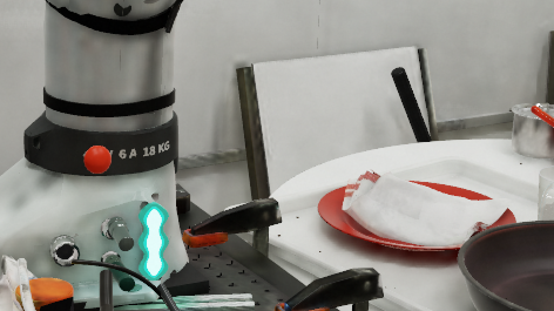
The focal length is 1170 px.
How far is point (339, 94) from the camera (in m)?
2.398
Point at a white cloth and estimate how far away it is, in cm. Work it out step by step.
Pixel: (427, 216)
Opposite edges: (345, 195), (486, 227)
Apparent size = √((486 − 345)² + (227 − 195)²) = 145 px
Real size ≈ 18.7 cm
Depth = focal length × real size ÷ apparent size = 1170 × 18.7 ÷ 145 = 150.9 cm
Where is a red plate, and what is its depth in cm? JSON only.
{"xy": [335, 215], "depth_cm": 151.0}
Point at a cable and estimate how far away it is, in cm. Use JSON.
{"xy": [169, 299], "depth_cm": 88.6}
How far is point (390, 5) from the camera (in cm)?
246.0
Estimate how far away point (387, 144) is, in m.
2.459
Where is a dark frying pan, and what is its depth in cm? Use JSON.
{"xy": [540, 293], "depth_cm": 133.6}
